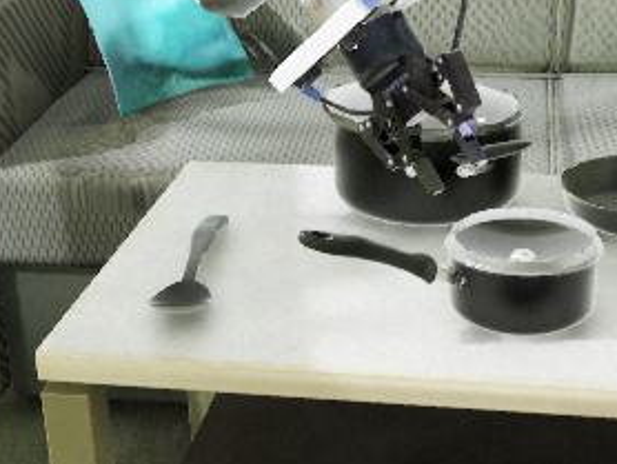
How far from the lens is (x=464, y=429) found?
166.7 centimetres

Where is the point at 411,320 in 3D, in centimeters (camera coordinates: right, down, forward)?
(10.2, 8.7, 131.3)

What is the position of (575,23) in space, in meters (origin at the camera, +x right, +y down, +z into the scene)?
(0.444, -0.345, 2.246)

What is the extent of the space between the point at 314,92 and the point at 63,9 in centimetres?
103.4

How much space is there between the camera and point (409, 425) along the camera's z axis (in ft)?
5.52

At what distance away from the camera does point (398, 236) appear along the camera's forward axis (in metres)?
1.52

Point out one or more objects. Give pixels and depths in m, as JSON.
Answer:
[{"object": "small black saucepan", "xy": [560, 291], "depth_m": 1.248}, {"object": "black cooking spoon", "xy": [200, 243], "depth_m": 1.439}, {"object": "small glass lid", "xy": [544, 234], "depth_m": 1.345}, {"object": "black frying pan", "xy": [587, 189], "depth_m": 1.615}]

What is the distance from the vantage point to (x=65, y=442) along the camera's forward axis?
1.32 m

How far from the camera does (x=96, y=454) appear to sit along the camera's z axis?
4.325 feet

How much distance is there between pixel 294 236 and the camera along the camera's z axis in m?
1.52

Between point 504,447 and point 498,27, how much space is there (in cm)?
87.7

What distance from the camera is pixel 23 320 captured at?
2.00 m

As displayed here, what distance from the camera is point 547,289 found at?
1.24m

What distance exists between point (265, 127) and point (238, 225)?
49.5 centimetres
